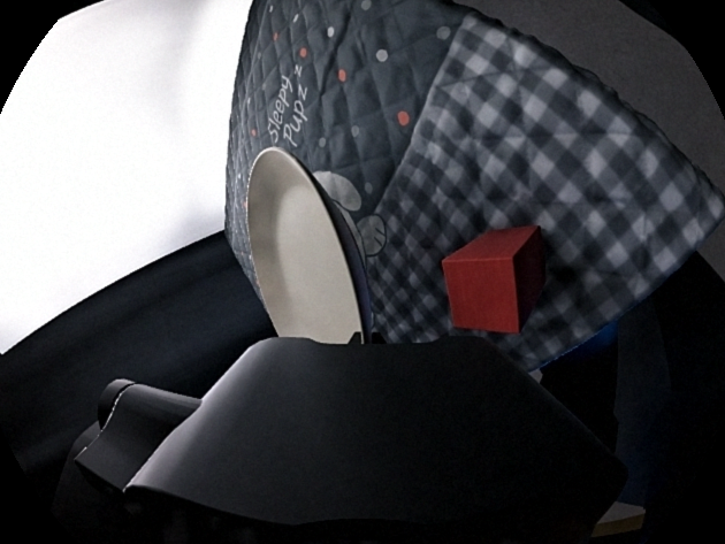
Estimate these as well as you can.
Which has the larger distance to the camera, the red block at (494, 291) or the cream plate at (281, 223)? the cream plate
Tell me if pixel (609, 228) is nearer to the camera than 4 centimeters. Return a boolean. false
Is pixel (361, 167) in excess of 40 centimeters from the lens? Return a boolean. false
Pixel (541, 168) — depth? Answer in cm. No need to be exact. 11 centimeters
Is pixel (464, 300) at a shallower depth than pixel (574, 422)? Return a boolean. false
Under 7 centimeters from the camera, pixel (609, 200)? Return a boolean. false
